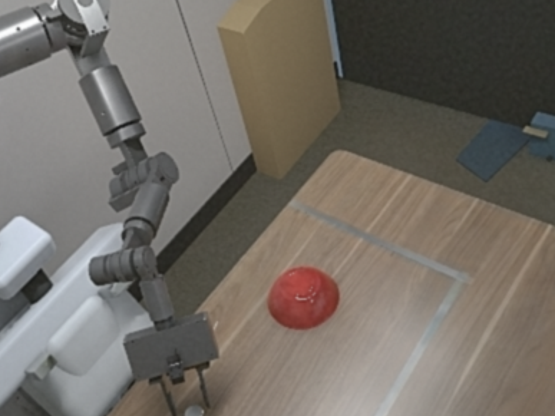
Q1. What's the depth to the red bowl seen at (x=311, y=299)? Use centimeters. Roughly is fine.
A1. That's 154 centimetres.

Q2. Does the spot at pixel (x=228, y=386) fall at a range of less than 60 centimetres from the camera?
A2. No.

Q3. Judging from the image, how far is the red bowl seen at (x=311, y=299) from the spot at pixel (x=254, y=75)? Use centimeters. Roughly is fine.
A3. ~134 centimetres

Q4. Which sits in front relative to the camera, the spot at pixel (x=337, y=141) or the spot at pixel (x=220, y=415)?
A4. Going with the spot at pixel (x=220, y=415).

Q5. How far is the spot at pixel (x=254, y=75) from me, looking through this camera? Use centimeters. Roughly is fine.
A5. It's about 268 centimetres away.

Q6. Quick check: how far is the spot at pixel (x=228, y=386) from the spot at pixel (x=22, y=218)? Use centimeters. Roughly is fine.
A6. I get 63 centimetres.

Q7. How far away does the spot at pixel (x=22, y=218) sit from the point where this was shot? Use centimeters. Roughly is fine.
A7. Looks like 168 centimetres.

